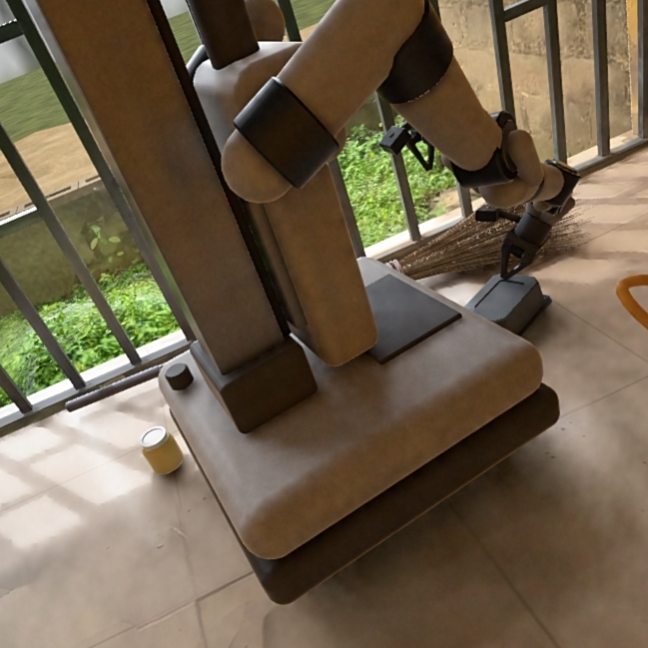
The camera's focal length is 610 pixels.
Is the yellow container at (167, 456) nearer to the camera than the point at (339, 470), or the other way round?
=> the point at (339, 470)
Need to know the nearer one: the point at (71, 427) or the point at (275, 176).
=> the point at (275, 176)
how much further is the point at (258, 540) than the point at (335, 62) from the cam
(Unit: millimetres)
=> 141 mm
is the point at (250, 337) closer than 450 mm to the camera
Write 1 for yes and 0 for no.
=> 0
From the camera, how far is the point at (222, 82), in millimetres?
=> 691 mm
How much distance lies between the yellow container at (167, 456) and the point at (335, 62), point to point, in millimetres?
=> 780 mm
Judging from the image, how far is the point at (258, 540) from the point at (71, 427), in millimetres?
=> 797 mm
